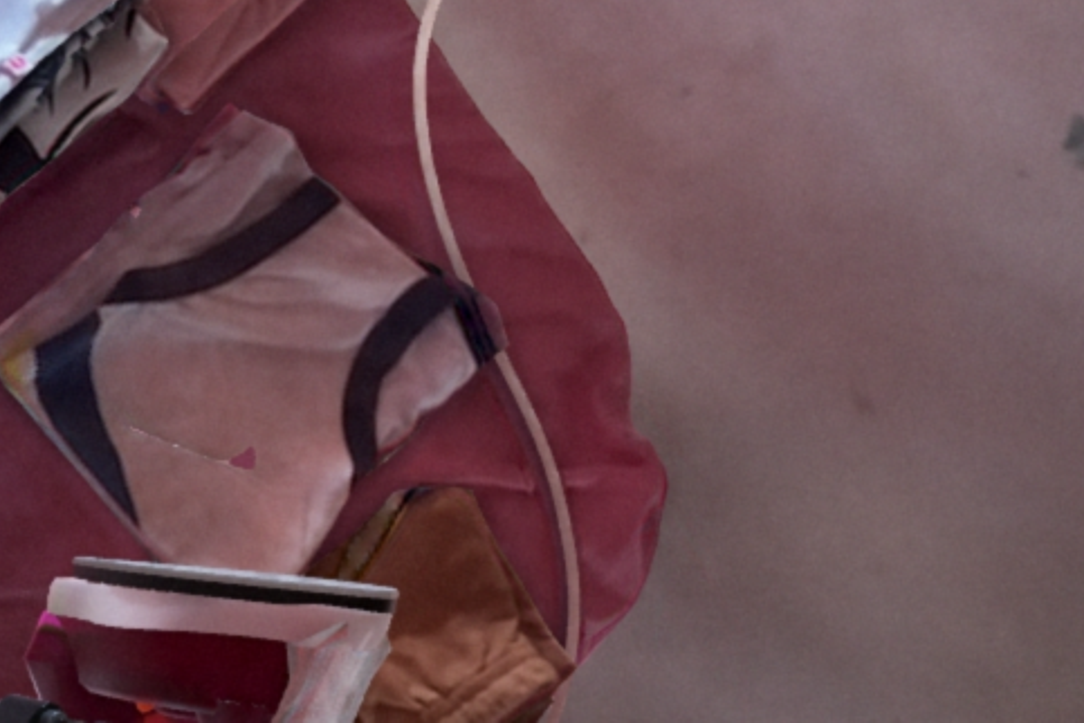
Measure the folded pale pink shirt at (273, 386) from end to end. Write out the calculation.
Real size ≈ 17.9 cm
Edge pixels: (105, 235), (370, 473)
Apparent size = √((370 − 105)² + (473 − 235)²) = 356 px
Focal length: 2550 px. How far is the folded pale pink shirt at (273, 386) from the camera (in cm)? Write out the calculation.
Distance from the camera = focal length × real size / apparent size = 2550 × 17.9 / 356 = 128.2 cm
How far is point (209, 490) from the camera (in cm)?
124.3
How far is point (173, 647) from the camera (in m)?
1.00
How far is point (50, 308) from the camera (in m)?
1.22
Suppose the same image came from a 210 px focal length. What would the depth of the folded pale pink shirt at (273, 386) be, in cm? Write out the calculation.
Distance from the camera = focal length × real size / apparent size = 210 × 17.9 / 356 = 10.6 cm
